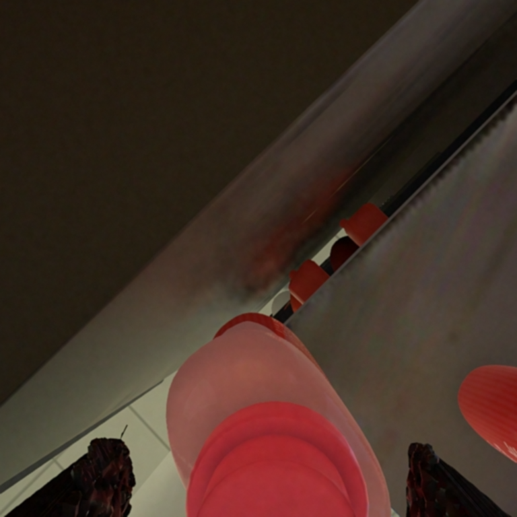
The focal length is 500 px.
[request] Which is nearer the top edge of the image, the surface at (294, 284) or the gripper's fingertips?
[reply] The surface at (294, 284) is closer to the top edge than the gripper's fingertips.
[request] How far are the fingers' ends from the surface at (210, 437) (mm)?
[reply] That's about 15mm.
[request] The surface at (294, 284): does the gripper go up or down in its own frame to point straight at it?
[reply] Go down.
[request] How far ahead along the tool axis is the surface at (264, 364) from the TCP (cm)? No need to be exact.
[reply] Approximately 3cm.
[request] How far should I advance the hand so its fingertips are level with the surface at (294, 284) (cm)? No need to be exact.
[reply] 25cm ahead.
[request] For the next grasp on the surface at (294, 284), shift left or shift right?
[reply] Easy: right.
